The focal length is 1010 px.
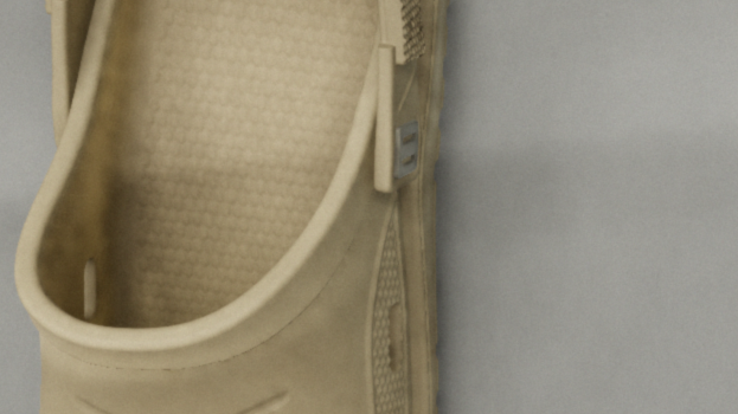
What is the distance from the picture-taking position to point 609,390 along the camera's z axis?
31.4 centimetres

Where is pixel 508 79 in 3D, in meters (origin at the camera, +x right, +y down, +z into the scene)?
(0.043, -0.039, 0.312)

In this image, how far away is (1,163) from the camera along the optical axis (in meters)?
0.346

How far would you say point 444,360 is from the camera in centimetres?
32.4

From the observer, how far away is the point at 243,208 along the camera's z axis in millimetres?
303

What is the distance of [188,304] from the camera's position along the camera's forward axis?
12.37 inches

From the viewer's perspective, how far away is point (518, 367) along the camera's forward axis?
31.9 centimetres

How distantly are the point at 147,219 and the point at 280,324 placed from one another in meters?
0.079

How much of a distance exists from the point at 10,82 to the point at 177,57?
7.6 cm

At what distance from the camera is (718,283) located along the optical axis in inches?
11.99

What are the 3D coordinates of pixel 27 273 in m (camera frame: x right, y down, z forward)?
(-0.078, 0.016, 0.246)

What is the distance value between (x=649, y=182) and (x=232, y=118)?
12.6cm

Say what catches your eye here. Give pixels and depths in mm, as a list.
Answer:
- beige clog (261, 335): 244 mm

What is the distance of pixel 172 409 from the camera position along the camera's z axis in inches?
10.14

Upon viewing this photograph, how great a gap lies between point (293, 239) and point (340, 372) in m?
0.051
